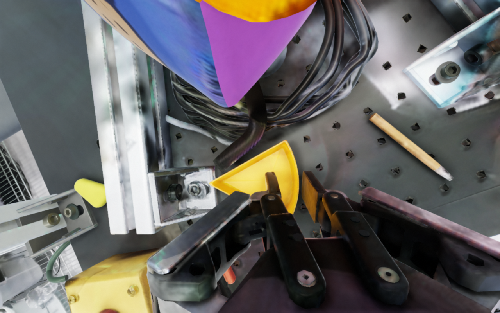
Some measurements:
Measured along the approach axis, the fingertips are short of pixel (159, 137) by 3.0 centimeters.
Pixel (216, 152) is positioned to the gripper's left.
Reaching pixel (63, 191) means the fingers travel 23.5 centimeters to the left, 4.1 centimeters down and 6.5 centimeters forward.
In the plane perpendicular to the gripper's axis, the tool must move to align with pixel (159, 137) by 10.6 centimeters to the left and 2.9 centimeters up.
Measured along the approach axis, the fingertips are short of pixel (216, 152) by 3.2 centimeters.
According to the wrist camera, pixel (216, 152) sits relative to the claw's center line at 1.5 centimeters up.
